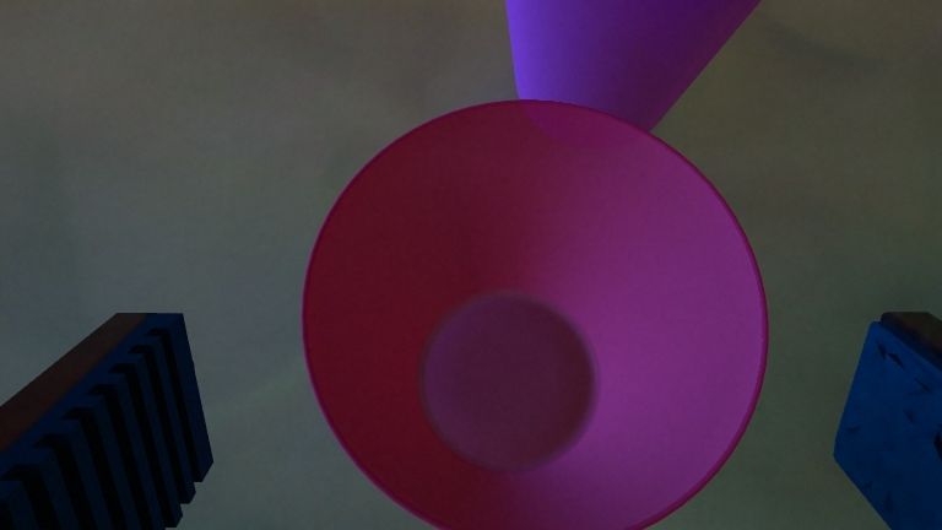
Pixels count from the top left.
how far is the point at (221, 133) in front of gripper along the direction its pointing
(1) 2.9 centimeters
(2) 30.2 centimeters
(3) 13.8 centimeters
(4) 6.3 centimeters
-> 3
From where this photo was taken, how far away is the point at (388, 53)?
(1) 15.0 centimeters
(2) 44.6 centimeters
(3) 21.6 centimeters
(4) 31.1 centimeters
-> 3
which way to nudge the arm for the point at (221, 133), left or right
(1) left
(2) right
-> 1
how far forward along the gripper's pointing direction is the pink cup at (591, 353) relative to the finger tips
(1) 18.0 centimeters
(2) 8.5 centimeters
-> 2
